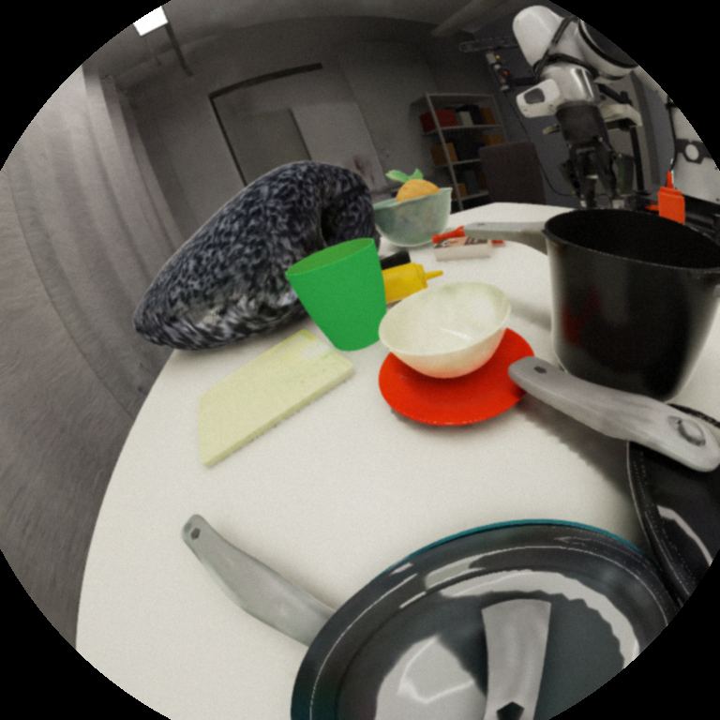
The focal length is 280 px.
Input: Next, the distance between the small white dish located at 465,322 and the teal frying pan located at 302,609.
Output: From the small white dish located at 465,322 to the teal frying pan located at 302,609 it is 189 millimeters.
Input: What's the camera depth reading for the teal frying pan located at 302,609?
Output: The depth of the teal frying pan located at 302,609 is 67 millimeters.
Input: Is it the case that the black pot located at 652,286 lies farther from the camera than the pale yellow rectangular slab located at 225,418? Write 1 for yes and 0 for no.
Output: 0
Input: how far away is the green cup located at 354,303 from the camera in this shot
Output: The distance from the camera to the green cup located at 354,303 comes out to 203 millimeters.
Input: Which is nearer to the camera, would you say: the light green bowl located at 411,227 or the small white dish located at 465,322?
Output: Comparing the light green bowl located at 411,227 with the small white dish located at 465,322, the nearer to the camera is the small white dish.
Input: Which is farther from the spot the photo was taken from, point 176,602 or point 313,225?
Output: Between point 176,602 and point 313,225, the object deeper in the scene is point 313,225.
